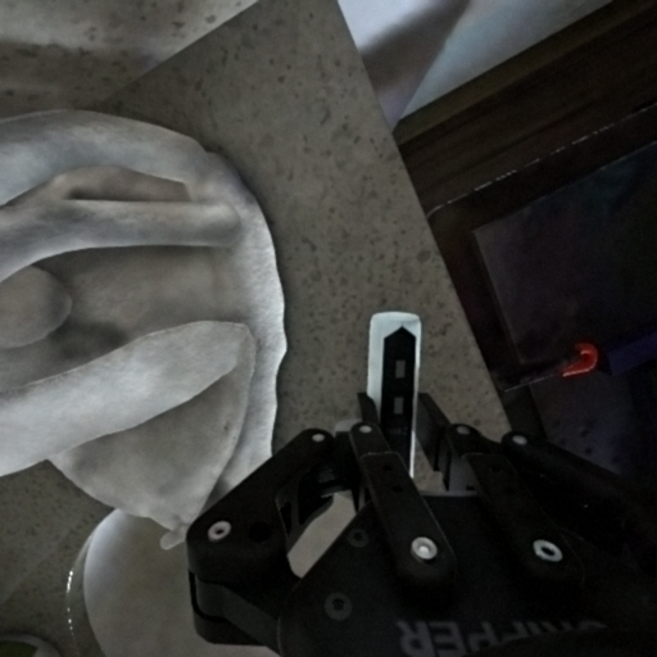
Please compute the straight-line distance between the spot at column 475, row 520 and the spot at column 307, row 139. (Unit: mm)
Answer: approximately 195 mm
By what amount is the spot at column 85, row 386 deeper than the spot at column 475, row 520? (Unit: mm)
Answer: approximately 78 mm
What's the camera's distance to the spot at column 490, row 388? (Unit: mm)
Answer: approximately 226 mm
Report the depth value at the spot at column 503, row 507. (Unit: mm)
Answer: approximately 78 mm
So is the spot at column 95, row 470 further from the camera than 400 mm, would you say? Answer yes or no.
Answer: no
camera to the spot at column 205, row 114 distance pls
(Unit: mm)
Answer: approximately 180 mm
